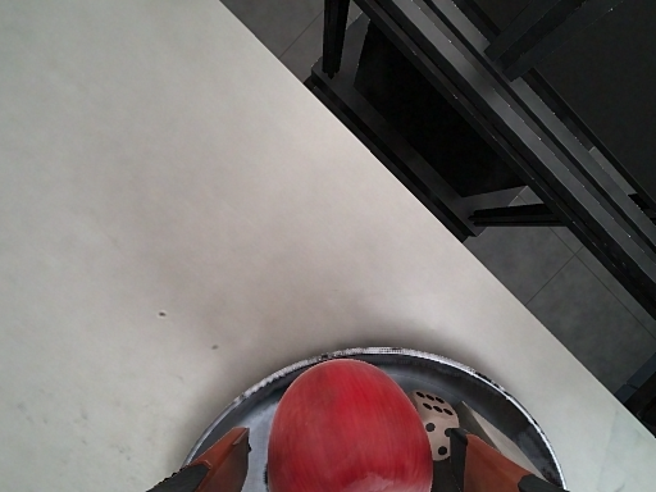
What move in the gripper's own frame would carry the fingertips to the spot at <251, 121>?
Should be 5.7 centimeters left, 18.0 centimeters up and 2.3 centimeters forward.
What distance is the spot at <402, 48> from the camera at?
It's about 21.2 centimeters away.
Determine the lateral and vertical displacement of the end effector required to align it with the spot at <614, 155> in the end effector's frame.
Shift it 19.6 centimeters right and 16.9 centimeters up.
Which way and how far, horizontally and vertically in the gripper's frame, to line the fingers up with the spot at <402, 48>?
In gripper coordinates, pointing the fingers straight at the spot at <402, 48> calls for a shift of 4.9 centimeters right and 26.1 centimeters up.
